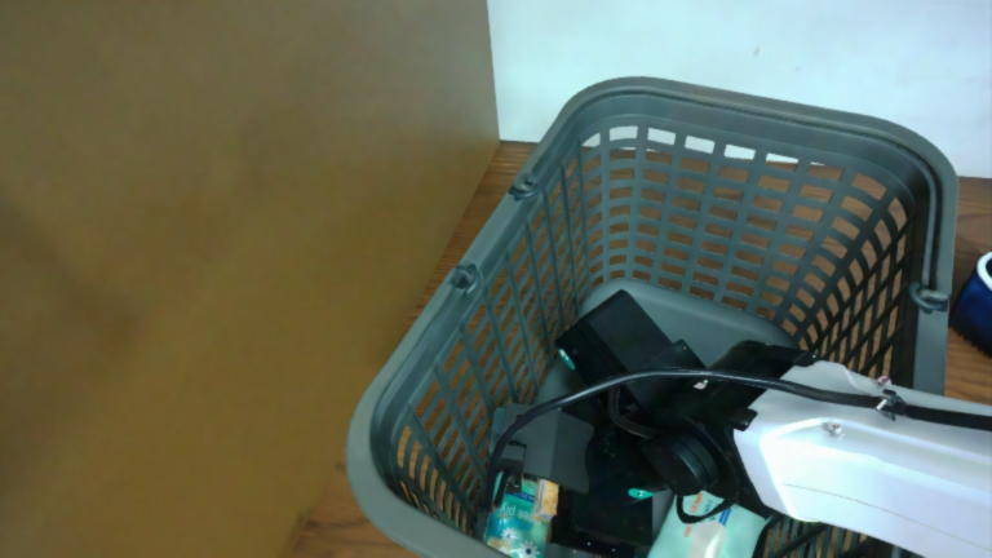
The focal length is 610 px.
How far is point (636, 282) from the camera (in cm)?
70.0
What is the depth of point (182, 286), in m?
0.389
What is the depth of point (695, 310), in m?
0.681
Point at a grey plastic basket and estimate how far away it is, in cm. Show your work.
Position in the image: (425, 344)
Edges: (364, 391), (954, 170)
Size in pixels = √((954 - 364)² + (391 - 170)²) = 630 px
True size ≈ 44.2 cm
Distance from the camera = focal length × true size / size in pixels = 610 × 44.2 / 630 = 42.8 cm
